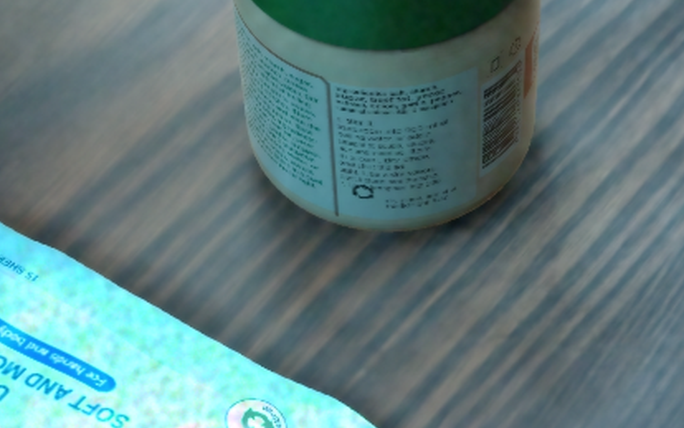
What is the depth value of the jar at column 460, row 90?
[A] 1067 mm [B] 609 mm
[B] 609 mm
What is the depth value of the spot at column 20, row 174?
[A] 287 mm [B] 189 mm [C] 662 mm [D] 436 mm
[C] 662 mm
What is the depth value of the spot at column 423, row 9?
[A] 586 mm [B] 279 mm [C] 193 mm [D] 405 mm
[A] 586 mm
What is the depth value of the spot at column 124, row 57?
[A] 1299 mm [B] 684 mm [C] 2468 mm [D] 4689 mm
[B] 684 mm
What is the depth value of the spot at column 255, row 157?
[A] 1250 mm [B] 351 mm [C] 663 mm [D] 186 mm
[C] 663 mm
What is the depth value of the spot at column 399, row 95?
[A] 944 mm [B] 605 mm [C] 388 mm [D] 1472 mm
[B] 605 mm
